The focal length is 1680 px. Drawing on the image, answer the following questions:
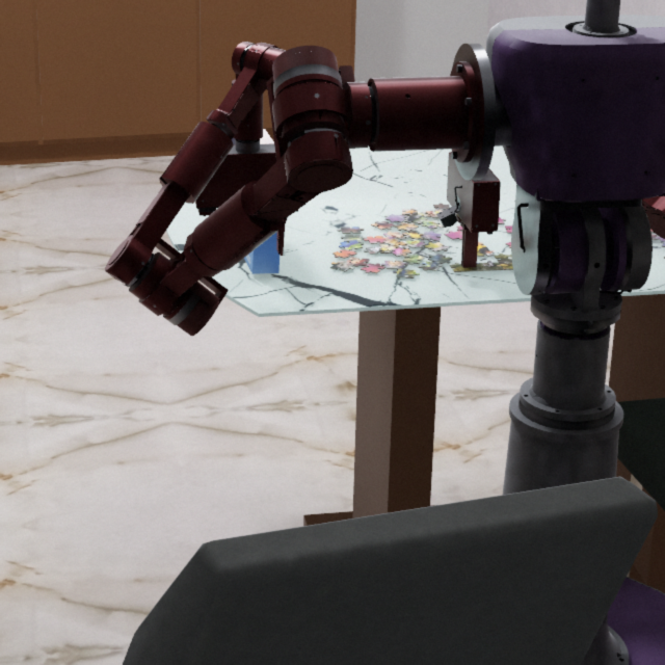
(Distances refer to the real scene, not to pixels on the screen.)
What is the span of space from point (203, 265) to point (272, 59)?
1.143 ft

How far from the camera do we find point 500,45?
2.118 meters

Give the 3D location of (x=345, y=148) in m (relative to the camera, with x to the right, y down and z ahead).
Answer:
(0.016, -0.229, 2.090)

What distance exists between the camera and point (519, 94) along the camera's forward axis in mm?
2102

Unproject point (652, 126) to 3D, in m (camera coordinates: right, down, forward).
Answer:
(0.406, -0.262, 2.133)

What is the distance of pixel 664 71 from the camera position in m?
2.105

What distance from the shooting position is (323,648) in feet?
5.326

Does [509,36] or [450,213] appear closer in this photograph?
[509,36]

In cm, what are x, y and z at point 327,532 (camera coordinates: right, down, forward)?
(-0.4, 19.0, 159.7)

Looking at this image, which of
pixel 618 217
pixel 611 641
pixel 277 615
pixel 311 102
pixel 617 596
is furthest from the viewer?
pixel 617 596

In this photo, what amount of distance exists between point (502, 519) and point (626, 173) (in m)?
0.687

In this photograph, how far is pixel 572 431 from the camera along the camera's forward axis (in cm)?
231.3

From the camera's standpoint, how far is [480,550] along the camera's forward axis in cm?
161.3

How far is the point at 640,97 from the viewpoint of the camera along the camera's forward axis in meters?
2.113

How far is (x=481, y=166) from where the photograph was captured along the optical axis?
83.71 inches

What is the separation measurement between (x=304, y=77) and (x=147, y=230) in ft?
1.217

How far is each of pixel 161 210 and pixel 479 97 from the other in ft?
1.668

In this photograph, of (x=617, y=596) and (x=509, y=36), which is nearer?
(x=509, y=36)

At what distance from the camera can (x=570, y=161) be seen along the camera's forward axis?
7.003ft

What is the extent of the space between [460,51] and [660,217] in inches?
21.21

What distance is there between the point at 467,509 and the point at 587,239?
2.225 ft

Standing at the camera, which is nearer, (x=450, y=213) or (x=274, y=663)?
(x=274, y=663)

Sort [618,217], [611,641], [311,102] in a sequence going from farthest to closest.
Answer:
[611,641] > [618,217] > [311,102]
